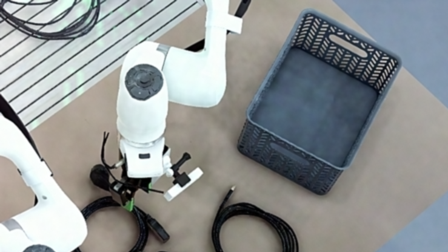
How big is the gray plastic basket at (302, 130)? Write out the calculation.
Actual size: about 32.6 cm
Edge pixels: (278, 174), (355, 31)
Size in the image = sqrt((355 - 278)^2 + (174 - 31)^2) = 162 px
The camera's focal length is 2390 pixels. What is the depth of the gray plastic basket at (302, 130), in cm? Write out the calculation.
Distance = focal length * actual size / size in the image = 2390 * 32.6 / 162 = 481.0 cm
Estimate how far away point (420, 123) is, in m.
4.794
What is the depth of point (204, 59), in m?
4.271
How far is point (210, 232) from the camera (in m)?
4.548
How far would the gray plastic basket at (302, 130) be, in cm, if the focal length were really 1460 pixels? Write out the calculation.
Distance = focal length * actual size / size in the image = 1460 * 32.6 / 162 = 293.8 cm
